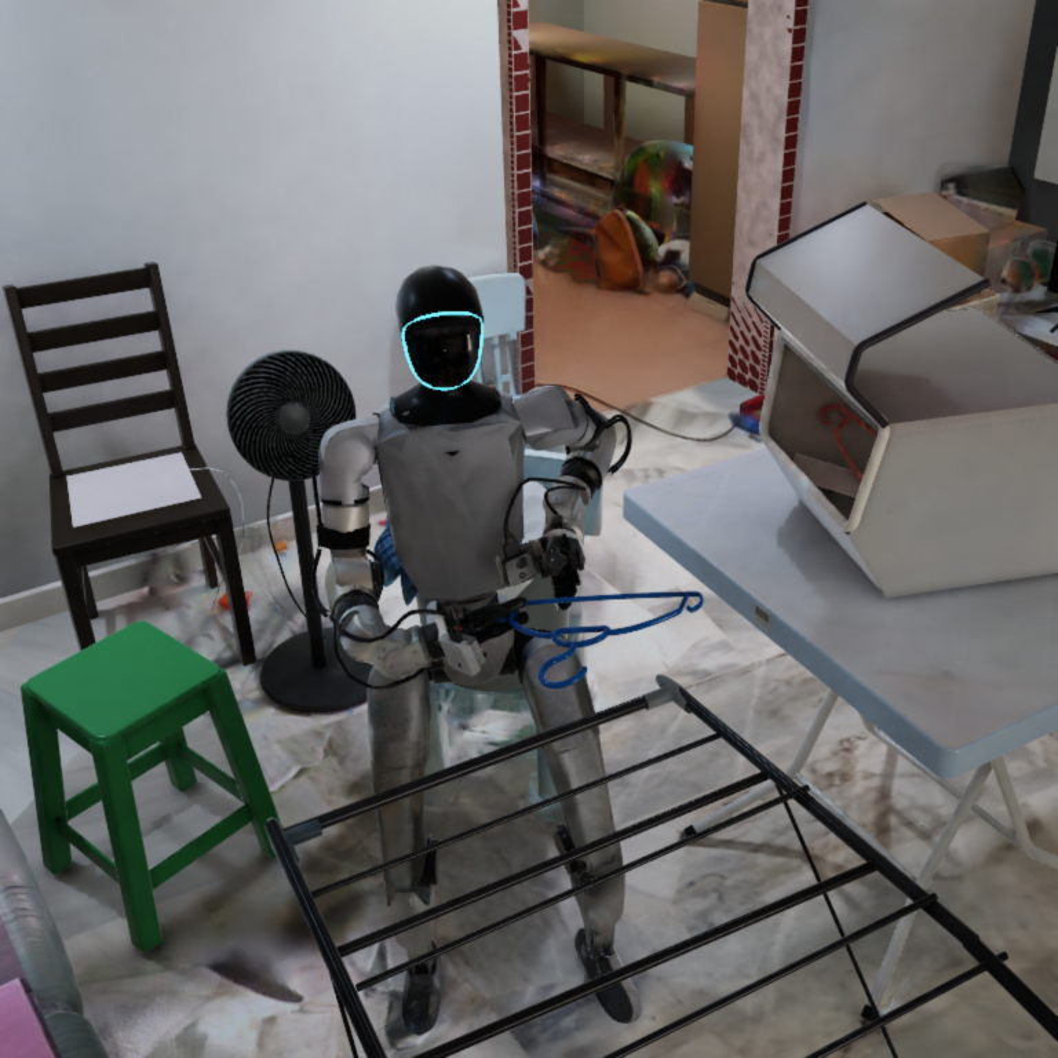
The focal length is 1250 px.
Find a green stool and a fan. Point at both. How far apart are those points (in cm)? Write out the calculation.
Green stool: at (130, 672), depth ≈ 224.1 cm
Fan: at (270, 383), depth ≈ 260.8 cm
Difference across the image ≈ 58.6 cm
Depth difference = 260.8 − 224.1 = 36.7 cm
Total distance = √(difference across the image² + depth difference²) = √(58.6² + 36.7²) = 69.1 cm
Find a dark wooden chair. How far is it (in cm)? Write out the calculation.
Location: (94, 528)
Edges: (49, 489), (203, 460)
Size in the image = √((203 − 49)² + (489 − 460)²) = 157 px
Physical size ≈ 34.9 cm
Distance from the camera = focal length × physical size / size in the image = 1250 × 34.9 / 157 = 277.9 cm
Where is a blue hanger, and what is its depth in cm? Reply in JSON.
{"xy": [550, 661], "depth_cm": 150.9}
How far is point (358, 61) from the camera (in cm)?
301.3
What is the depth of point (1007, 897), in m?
2.330
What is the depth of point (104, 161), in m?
2.811
